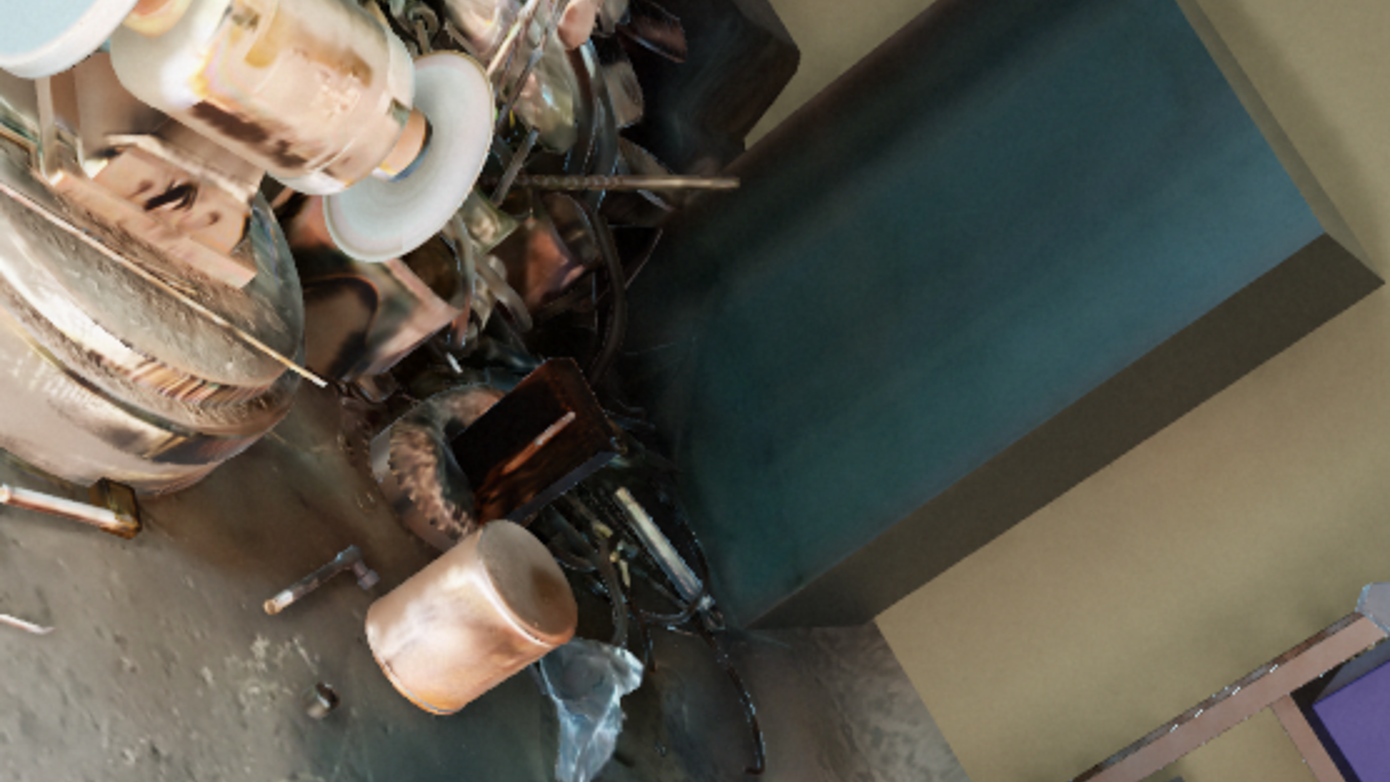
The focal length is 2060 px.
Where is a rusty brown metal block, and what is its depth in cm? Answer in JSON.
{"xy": [516, 458], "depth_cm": 193.6}
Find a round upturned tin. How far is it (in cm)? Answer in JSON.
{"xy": [518, 600], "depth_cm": 174.4}
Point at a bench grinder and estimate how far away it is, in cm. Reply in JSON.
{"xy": [281, 81], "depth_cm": 152.7}
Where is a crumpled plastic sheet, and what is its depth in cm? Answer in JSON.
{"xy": [586, 670], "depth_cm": 199.0}
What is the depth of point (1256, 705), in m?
2.162
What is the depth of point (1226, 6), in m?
2.577
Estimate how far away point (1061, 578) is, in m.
2.672
